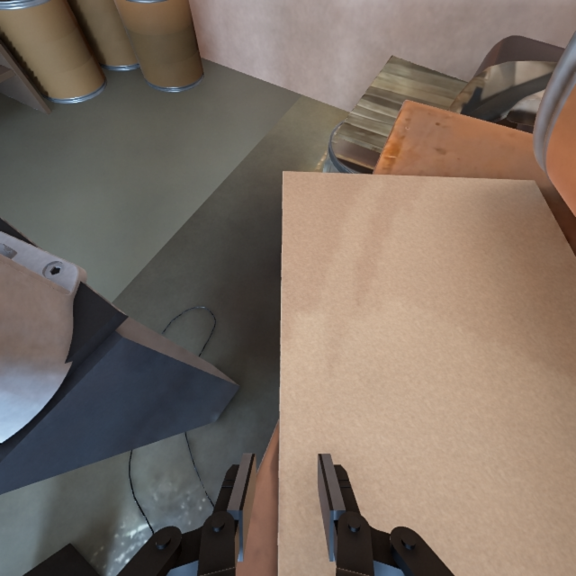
the surface at (x=552, y=140) offset from fingertips: right 23.1 centimeters, then up 22.7 centimeters, then forward 9.3 centimeters
the surface at (x=341, y=415) L/R of the gripper: right
lens-to-surface at (x=341, y=415) distance: 18.9 centimeters
the surface at (x=508, y=380) offset from gripper (L/R): right 18.0 centimeters
the surface at (x=341, y=415) vert. offset from the gripper axis, wrist cam: up 0.4 centimeters
